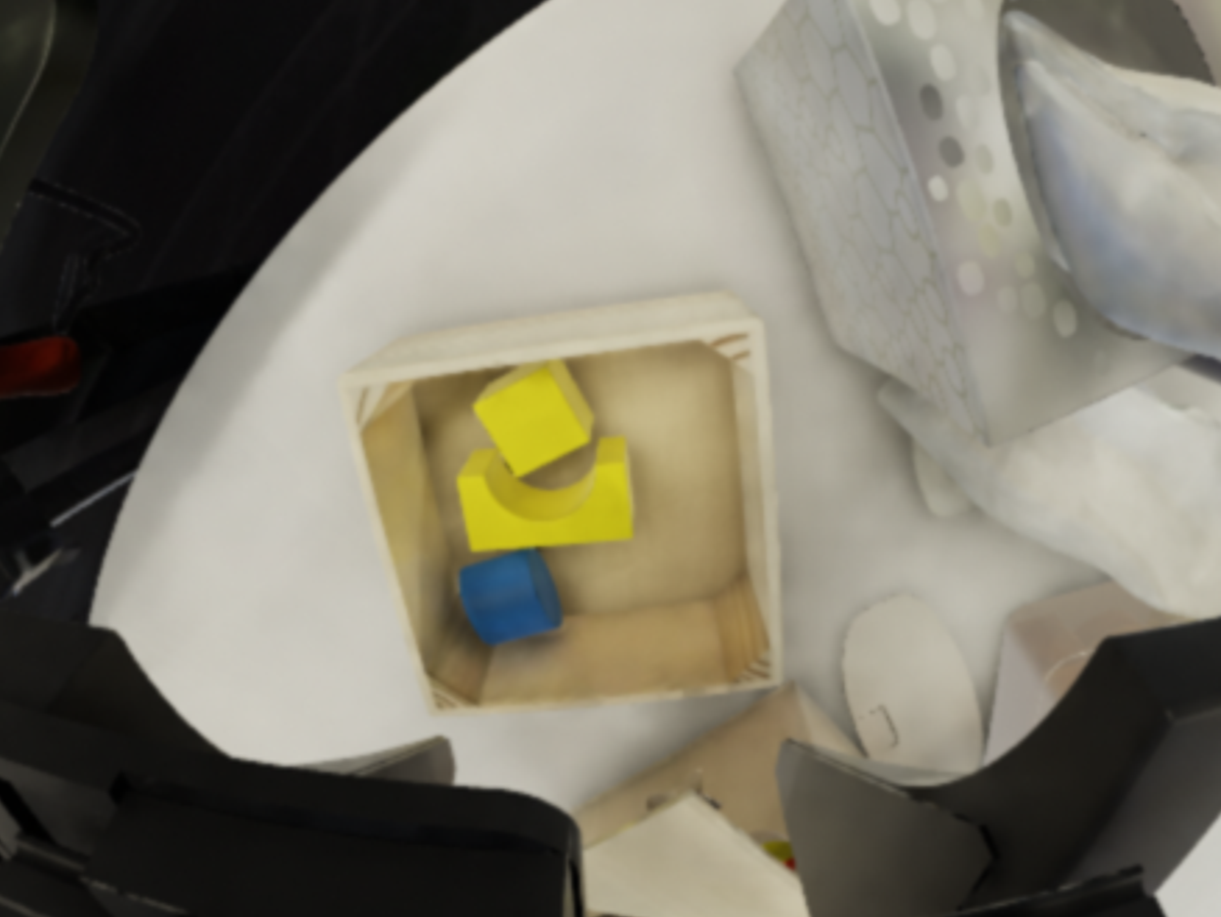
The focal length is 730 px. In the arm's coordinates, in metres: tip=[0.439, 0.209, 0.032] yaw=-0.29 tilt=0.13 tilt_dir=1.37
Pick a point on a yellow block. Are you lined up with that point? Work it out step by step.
Yellow block: pixel (519, 525)
Going straight down, the gripper lands at: (621, 535)
Offset right in the image ≈ -0.037 m
Offset up in the image ≈ 0.004 m
Image right, in the arm's axes = (cos(yaw), sin(yaw)) = (cos(-0.29), sin(-0.29)) = (0.958, -0.286)
Image up, in the arm's axes = (-sin(yaw), cos(yaw)) = (0.286, 0.958)
Move = offset right * image right + offset up * image up = -0.037 * (0.958, -0.286) + 0.004 * (0.286, 0.958) = (-0.034, 0.014) m
Target = tip + move = (0.439, 0.209) + (-0.034, 0.014) = (0.405, 0.223) m
Distance to move = sqrt((-0.034)^2 + 0.014^2) = 0.037 m
Lined up (within 0.02 m)? 0.037 >= 0.02, so no
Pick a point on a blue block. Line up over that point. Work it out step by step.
Blue block: pixel (514, 609)
Going straight down, the gripper lands at: (621, 535)
Offset right in the image ≈ -0.041 m
Offset up in the image ≈ -0.033 m
Image right, in the arm's axes = (cos(yaw), sin(yaw)) = (cos(-0.29), sin(-0.29)) = (0.958, -0.286)
Image up, in the arm's axes = (-sin(yaw), cos(yaw)) = (0.286, 0.958)
Move = offset right * image right + offset up * image up = -0.041 * (0.958, -0.286) + (-0.033) * (0.286, 0.958) = (-0.049, -0.020) m
Target = tip + move = (0.439, 0.209) + (-0.049, -0.020) = (0.390, 0.189) m
Distance to move = sqrt((-0.049)^2 + (-0.020)^2) = 0.053 m
Lined up already (within 0.02 m)? 0.053 >= 0.02, so no
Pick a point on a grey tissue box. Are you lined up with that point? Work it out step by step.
Grey tissue box: pixel (904, 45)
Going straight down, the gripper lands at: (621, 535)
Offset right in the image ≈ 0.055 m
Offset up in the image ≈ 0.149 m
Image right, in the arm's axes = (cos(yaw), sin(yaw)) = (cos(-0.29), sin(-0.29)) = (0.958, -0.286)
Image up, in the arm's axes = (-sin(yaw), cos(yaw)) = (0.286, 0.958)
Move = offset right * image right + offset up * image up = 0.055 * (0.958, -0.286) + 0.149 * (0.286, 0.958) = (0.095, 0.127) m
Target = tip + move = (0.439, 0.209) + (0.095, 0.127) = (0.534, 0.336) m
Distance to move = sqrt(0.095^2 + 0.127^2) = 0.159 m
Lined up (within 0.02 m)? 0.159 >= 0.02, so no
